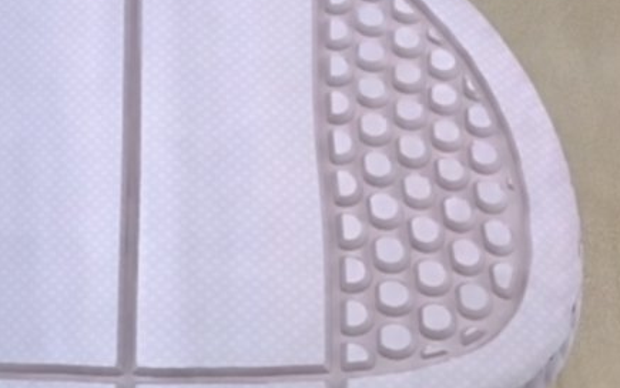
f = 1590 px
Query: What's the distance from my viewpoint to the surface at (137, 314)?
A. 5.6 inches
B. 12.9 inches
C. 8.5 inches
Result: C.
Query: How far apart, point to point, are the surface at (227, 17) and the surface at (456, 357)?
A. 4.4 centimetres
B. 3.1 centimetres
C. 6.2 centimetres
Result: C.
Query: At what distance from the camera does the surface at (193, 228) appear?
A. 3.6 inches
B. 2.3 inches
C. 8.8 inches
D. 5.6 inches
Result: C.
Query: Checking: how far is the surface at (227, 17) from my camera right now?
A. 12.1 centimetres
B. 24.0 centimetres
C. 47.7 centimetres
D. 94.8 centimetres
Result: B.
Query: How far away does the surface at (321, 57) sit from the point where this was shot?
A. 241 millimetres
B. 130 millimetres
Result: A.
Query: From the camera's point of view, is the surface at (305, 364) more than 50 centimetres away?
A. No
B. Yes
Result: A.
